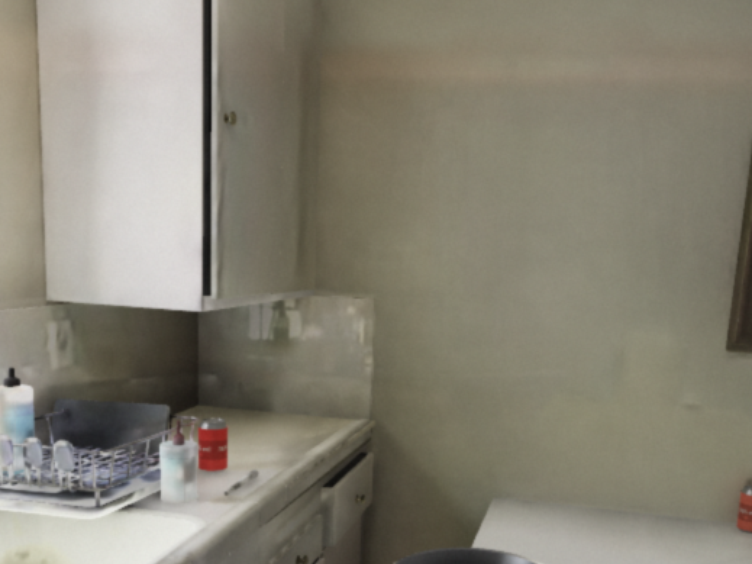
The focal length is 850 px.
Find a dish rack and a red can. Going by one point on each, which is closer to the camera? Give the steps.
Dish rack: pixel (29, 490), depth ≈ 169.9 cm
Red can: pixel (213, 445), depth ≈ 191.7 cm
Compare the depths: 169.9 < 191.7
Answer: dish rack
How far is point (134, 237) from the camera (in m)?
1.830
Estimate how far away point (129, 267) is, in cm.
184.5
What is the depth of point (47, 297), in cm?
190.1
